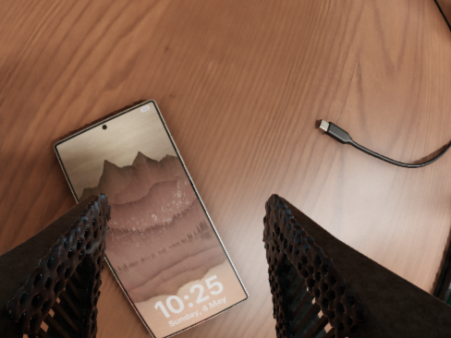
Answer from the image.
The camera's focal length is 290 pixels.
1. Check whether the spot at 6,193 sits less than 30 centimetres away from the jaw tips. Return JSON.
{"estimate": true}
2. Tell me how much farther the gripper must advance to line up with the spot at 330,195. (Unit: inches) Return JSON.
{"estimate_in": 3.5}
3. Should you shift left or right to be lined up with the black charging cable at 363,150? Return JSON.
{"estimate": "right"}
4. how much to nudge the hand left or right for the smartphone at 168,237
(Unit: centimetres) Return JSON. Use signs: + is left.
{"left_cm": 1.5}
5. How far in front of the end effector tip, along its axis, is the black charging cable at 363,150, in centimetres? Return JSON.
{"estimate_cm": 11.2}
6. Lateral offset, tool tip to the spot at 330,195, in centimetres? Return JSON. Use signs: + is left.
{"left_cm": -11.4}
